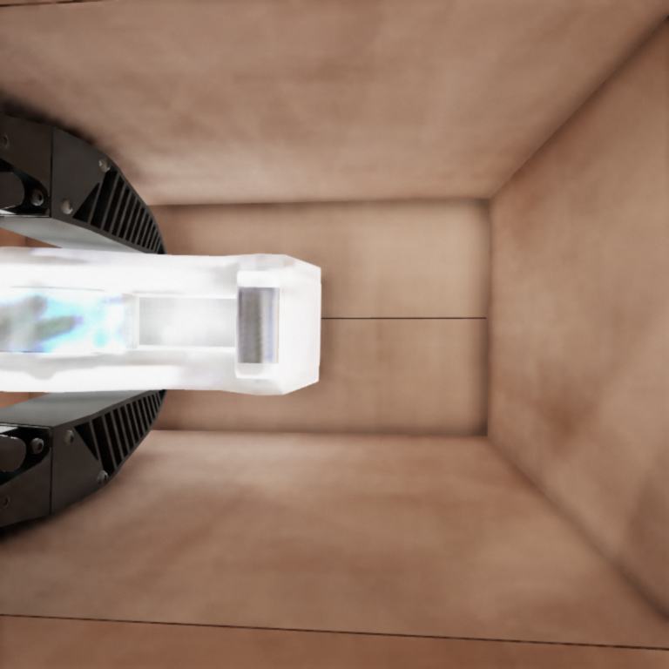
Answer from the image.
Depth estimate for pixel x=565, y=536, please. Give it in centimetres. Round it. 11cm.
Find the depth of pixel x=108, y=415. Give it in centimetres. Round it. 14cm.
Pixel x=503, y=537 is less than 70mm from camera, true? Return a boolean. False
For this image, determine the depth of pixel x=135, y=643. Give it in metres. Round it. 0.07m.
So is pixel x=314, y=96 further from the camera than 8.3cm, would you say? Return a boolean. True
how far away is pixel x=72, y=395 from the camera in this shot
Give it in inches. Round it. 6in.
